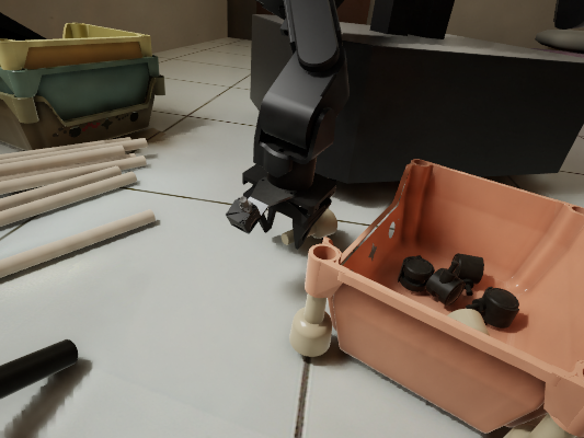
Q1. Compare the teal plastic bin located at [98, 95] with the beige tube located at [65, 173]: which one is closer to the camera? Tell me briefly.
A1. It's the beige tube.

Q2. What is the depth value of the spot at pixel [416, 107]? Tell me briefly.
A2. I'd estimate 54.6cm.

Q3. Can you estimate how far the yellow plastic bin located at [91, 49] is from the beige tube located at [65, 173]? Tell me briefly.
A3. ~24.9cm

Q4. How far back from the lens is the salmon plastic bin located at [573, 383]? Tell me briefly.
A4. About 20.8cm from the camera.

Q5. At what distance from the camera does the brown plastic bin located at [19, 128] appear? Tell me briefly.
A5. It's 62.8cm away.

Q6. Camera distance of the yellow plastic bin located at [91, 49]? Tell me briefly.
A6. 66.4cm or so.

